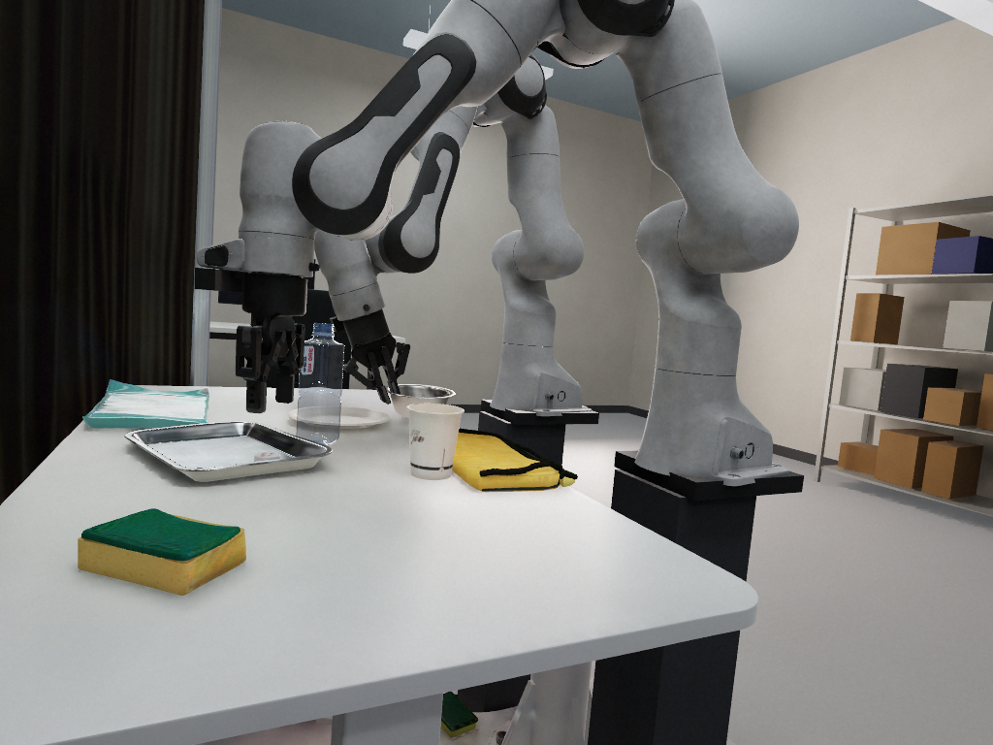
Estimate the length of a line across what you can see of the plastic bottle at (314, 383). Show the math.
Actual size ≈ 6.2 cm
Opposite edges: (298, 383), (342, 385)
Size in pixels = sqrt((342 - 298)^2 + (385 - 383)^2) = 44 px
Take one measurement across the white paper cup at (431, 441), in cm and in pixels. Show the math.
Actual size ≈ 6.0 cm
Opposite edges: (409, 441), (456, 441)
Size in pixels = 456 - 409 = 47 px
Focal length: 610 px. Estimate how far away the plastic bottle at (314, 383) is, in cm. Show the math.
Distance from the camera = focal length * actual size / size in pixels = 610 * 6.2 / 44 = 86.0 cm
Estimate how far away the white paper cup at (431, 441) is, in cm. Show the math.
Distance from the camera = focal length * actual size / size in pixels = 610 * 6.0 / 47 = 77.9 cm
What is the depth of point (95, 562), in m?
0.448
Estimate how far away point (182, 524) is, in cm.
48.6
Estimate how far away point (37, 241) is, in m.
1.150
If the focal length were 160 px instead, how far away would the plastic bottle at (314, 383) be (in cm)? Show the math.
Distance from the camera = focal length * actual size / size in pixels = 160 * 6.2 / 44 = 22.5 cm
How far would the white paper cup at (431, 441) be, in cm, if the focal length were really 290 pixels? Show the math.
Distance from the camera = focal length * actual size / size in pixels = 290 * 6.0 / 47 = 37.0 cm
